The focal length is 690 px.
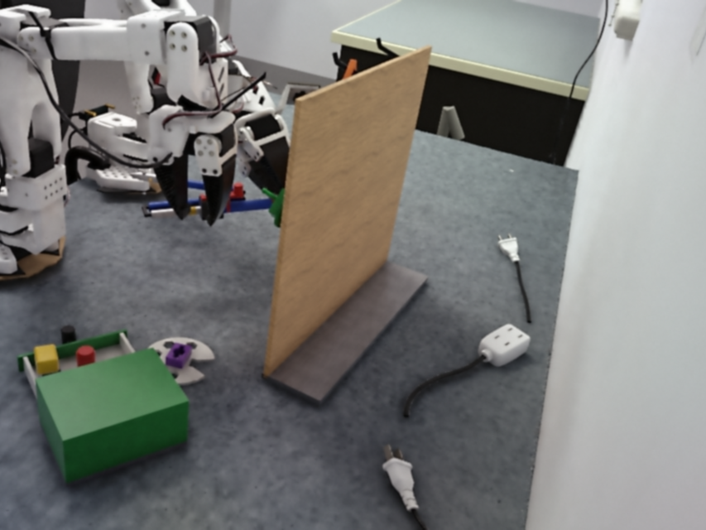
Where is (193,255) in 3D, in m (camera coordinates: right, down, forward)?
(-0.181, -0.011, 0.773)

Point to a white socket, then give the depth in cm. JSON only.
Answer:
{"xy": [502, 347], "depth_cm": 68.3}

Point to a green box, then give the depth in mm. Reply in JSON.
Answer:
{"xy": [121, 431], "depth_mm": 485}

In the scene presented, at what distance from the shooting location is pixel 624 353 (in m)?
0.368

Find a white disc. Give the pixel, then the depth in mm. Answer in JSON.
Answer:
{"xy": [174, 358], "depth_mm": 600}

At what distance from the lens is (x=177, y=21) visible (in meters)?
0.531

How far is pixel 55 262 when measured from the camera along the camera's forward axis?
0.699m

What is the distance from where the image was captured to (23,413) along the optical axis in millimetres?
533

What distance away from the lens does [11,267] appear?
0.664 meters

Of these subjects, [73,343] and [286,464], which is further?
[73,343]

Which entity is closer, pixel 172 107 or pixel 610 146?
pixel 172 107

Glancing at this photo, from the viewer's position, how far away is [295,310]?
610 millimetres

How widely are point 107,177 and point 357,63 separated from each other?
114.4 centimetres

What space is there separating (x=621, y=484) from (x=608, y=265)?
25.7 cm

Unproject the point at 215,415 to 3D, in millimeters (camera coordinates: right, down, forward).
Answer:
(-114, 124, 566)

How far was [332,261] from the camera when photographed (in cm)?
64.9

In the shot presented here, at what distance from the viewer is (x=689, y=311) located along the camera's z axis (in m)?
0.273

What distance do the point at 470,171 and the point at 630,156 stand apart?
21.01 inches

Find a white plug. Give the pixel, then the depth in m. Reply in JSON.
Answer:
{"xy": [401, 481], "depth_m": 0.518}

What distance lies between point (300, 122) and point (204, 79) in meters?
0.113

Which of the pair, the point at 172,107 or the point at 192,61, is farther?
the point at 172,107

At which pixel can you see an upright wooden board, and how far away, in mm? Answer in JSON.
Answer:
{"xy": [343, 172], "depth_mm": 595}
